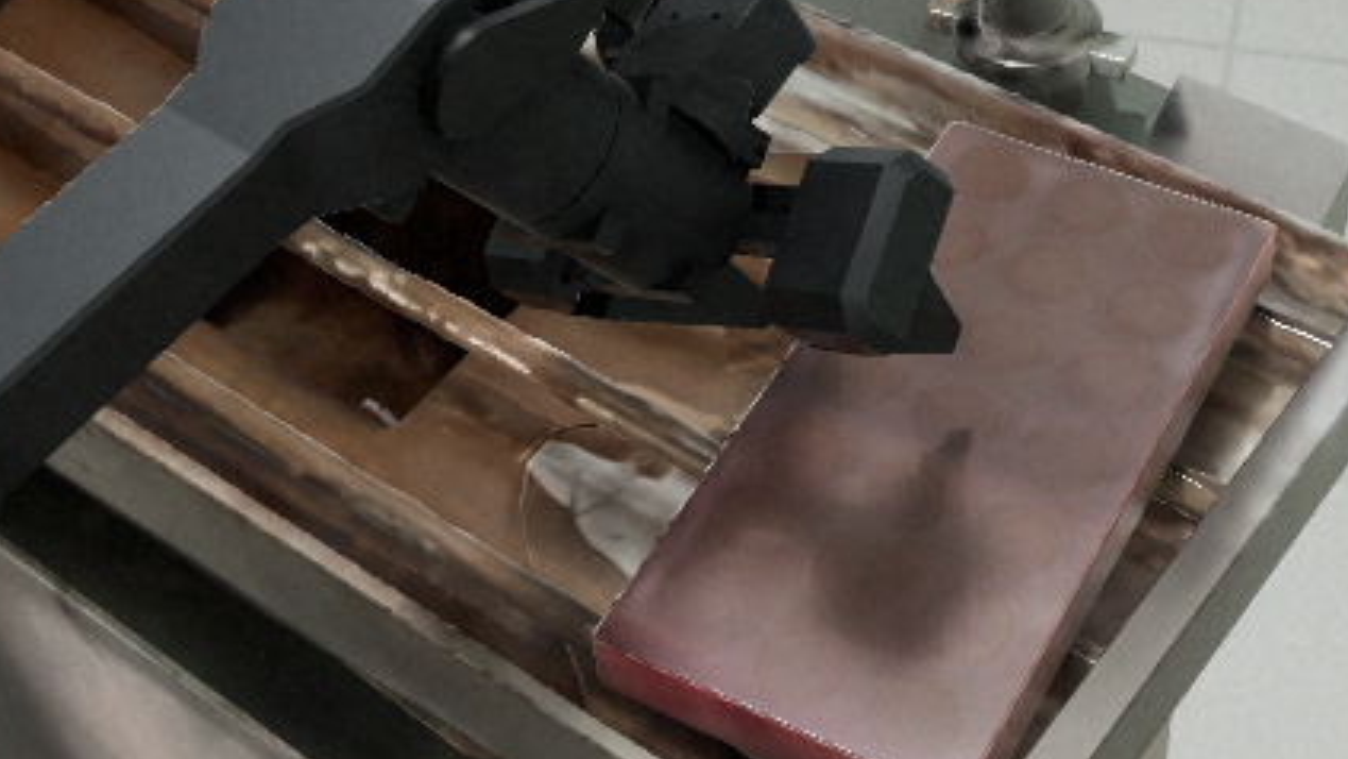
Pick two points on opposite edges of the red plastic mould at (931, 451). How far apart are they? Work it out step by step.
Physical size ≈ 13.7 cm
Endpoints: (777, 368), (1121, 553)
Size in pixels = √((1121 − 777)² + (553 − 368)²) = 391 px
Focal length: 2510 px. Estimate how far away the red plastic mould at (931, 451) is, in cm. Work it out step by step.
Depth = focal length × physical size ÷ size in pixels = 2510 × 13.7 ÷ 391 = 87.9 cm
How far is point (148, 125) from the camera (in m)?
0.677
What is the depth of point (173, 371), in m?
0.956
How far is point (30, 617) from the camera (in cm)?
105.0
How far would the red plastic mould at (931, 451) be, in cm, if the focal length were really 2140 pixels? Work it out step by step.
Depth = focal length × physical size ÷ size in pixels = 2140 × 13.7 ÷ 391 = 75.0 cm
